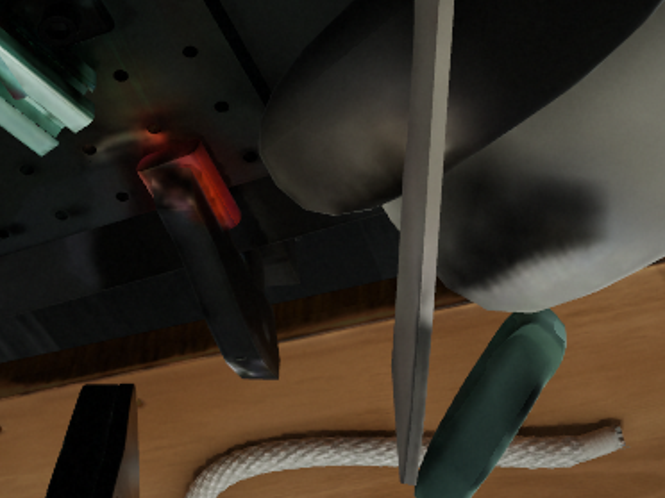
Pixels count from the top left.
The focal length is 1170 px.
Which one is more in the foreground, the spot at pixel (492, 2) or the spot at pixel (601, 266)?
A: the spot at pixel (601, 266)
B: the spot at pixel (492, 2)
B: the spot at pixel (492, 2)
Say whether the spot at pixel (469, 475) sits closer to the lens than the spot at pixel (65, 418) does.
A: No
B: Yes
B: Yes
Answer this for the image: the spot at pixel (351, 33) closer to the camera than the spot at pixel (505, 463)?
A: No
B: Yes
B: Yes
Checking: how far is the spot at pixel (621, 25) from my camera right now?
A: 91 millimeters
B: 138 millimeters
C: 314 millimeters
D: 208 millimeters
D: 208 millimeters
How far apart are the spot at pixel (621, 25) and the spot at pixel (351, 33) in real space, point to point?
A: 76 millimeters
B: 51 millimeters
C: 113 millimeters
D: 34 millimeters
B: 51 millimeters
